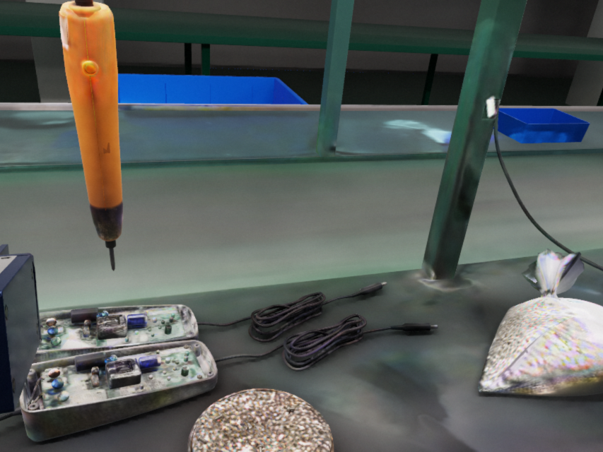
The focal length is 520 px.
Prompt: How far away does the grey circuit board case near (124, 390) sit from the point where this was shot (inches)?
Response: About 20.8 in

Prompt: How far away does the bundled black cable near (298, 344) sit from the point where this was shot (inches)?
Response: About 25.2 in

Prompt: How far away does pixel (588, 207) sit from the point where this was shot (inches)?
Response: About 45.8 in

